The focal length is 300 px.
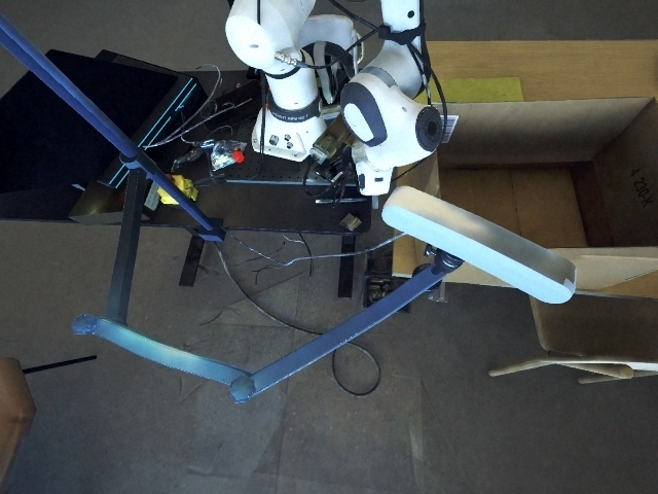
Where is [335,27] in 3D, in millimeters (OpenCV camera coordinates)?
(17, -559, 755)

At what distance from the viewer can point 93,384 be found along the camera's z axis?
1.479 meters

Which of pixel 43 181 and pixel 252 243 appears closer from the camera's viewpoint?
pixel 43 181

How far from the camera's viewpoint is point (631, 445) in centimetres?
121.4

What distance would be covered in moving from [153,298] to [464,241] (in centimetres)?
175.1

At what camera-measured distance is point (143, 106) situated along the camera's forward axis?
0.839 meters

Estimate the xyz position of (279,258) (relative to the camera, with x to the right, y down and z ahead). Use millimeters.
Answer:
(-274, 65, 1631)

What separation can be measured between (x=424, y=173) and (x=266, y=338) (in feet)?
3.707

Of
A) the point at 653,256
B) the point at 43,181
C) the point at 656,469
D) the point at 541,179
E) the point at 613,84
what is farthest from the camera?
the point at 656,469

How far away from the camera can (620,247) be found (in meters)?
0.516

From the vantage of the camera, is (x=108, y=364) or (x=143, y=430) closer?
(x=143, y=430)

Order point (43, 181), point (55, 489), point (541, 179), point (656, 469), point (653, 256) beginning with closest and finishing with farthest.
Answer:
point (653, 256) < point (43, 181) < point (541, 179) < point (656, 469) < point (55, 489)

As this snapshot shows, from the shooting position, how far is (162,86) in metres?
0.870

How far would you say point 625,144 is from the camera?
68.1 cm

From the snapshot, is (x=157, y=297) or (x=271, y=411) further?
(x=157, y=297)

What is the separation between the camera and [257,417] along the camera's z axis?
1.365 meters

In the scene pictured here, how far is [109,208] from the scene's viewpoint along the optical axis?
0.816 meters

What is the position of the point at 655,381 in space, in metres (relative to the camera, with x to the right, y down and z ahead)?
(1.412, 0.580, 1.284)

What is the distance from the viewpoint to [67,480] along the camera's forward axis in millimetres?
1341

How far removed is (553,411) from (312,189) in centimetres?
140.3

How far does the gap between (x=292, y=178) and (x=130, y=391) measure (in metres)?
1.390

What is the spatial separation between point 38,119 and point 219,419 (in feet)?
4.279

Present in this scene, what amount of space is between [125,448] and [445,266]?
175.2cm
